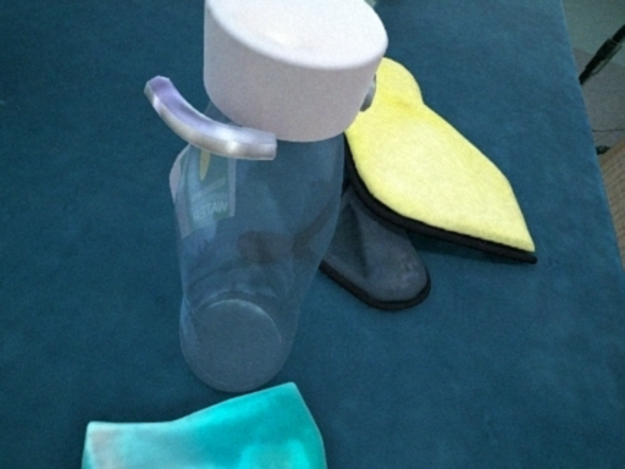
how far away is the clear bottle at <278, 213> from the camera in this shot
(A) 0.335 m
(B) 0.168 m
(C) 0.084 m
C
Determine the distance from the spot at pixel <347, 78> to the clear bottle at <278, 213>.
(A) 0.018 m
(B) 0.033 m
B
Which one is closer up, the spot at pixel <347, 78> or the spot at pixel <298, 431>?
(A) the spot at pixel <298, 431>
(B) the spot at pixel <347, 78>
B
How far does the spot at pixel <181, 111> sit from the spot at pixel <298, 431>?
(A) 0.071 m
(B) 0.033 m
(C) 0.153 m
C
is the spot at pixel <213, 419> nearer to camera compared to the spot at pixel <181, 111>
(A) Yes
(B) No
B
